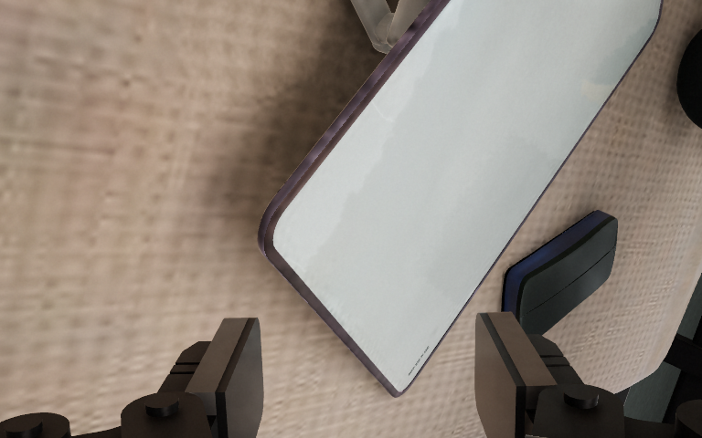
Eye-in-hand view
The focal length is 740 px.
Is the white board at x=441, y=162 nearer to the point the photo was taken from than the surface at x=326, y=218?
No
Is the black block at x=556, y=262 nearer to the point the photo was taken from than the surface at x=604, y=6?
No
Is the surface at x=238, y=385 nearer to the point the photo was taken from than the surface at x=478, y=218?
Yes
Is the surface at x=558, y=102 nearer to the point the photo was taken from than the surface at x=423, y=125?
No
Not the pixel distance, the real one: how far is the black block at x=556, y=262 from the white board at x=441, y=162?
About 18 cm
